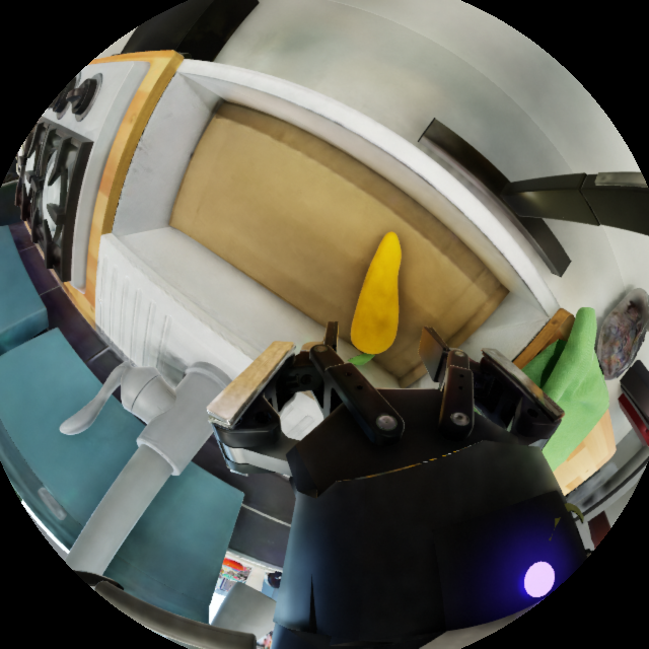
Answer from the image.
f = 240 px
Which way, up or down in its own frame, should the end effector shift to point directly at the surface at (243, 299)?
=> Up.
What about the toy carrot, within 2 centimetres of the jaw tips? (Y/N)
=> N.
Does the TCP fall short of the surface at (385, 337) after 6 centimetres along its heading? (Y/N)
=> N.
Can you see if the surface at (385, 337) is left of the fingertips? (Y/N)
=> N.
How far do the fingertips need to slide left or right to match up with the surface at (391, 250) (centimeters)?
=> Right by 1.0 centimetres.
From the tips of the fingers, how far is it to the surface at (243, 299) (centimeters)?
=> 12.1 centimetres.
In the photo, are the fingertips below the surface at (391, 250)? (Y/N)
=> Y.
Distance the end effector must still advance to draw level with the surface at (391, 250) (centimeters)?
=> 3.0 centimetres.
